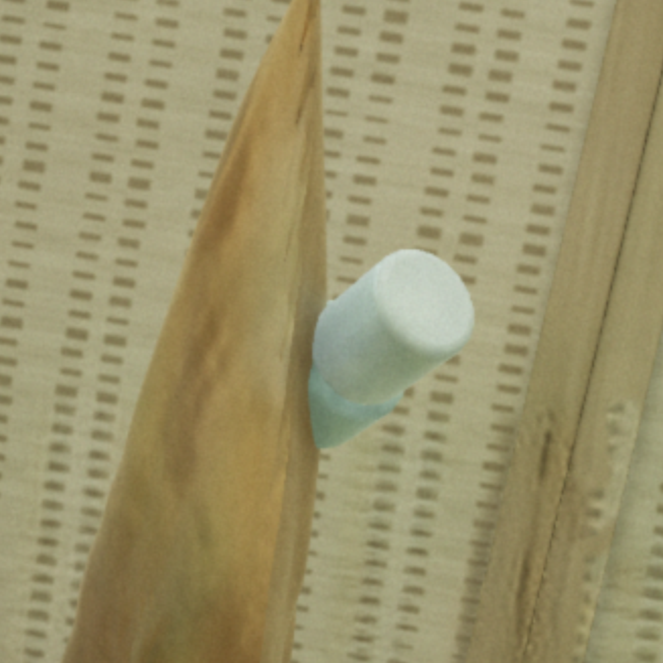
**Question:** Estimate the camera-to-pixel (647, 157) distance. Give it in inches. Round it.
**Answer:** 28 inches

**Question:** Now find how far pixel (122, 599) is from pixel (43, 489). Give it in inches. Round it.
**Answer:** 23 inches

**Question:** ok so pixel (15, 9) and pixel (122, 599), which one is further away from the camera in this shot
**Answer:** Pixel (15, 9)

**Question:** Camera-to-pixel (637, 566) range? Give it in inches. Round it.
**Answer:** 29 inches

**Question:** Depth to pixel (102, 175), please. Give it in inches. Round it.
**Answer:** 30 inches

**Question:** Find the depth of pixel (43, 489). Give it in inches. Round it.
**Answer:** 31 inches

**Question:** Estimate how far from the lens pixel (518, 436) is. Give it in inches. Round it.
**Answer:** 29 inches

